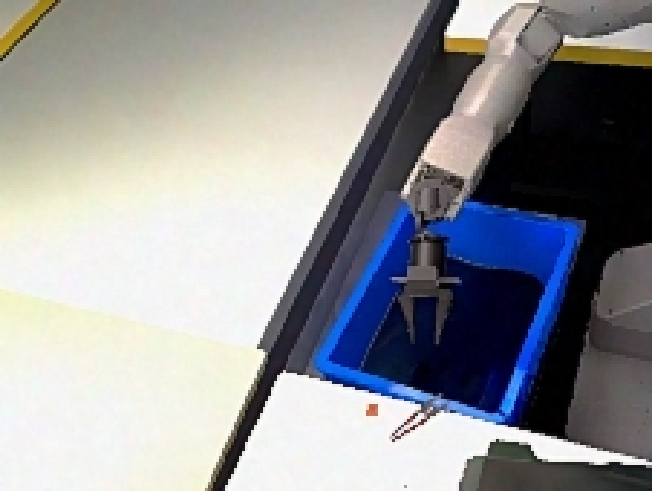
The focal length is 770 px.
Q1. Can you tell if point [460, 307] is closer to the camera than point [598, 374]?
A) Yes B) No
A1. A

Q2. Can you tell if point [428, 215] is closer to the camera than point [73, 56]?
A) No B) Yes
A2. B

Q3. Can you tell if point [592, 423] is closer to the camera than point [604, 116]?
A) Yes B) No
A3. A

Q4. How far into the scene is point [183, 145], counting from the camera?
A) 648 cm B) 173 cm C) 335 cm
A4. B

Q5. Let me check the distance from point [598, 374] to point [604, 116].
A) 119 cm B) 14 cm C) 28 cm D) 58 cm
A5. A

